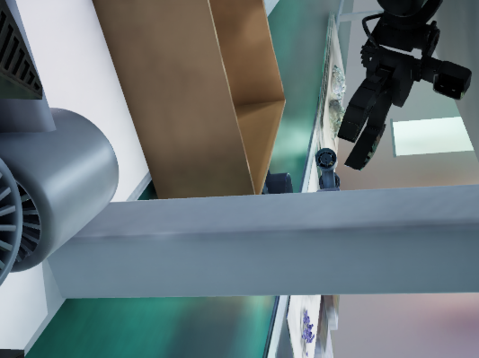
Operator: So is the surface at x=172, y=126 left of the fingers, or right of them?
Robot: Right.
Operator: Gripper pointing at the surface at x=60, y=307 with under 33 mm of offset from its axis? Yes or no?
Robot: No.
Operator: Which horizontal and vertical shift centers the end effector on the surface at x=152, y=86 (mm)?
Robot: Right by 0 mm / up by 105 mm.
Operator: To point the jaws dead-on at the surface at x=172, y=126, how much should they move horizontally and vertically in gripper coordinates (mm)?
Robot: Right by 13 mm / up by 78 mm.
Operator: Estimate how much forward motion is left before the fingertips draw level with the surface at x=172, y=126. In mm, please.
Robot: 251 mm.
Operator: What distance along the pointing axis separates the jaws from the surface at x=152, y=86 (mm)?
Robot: 230 mm.
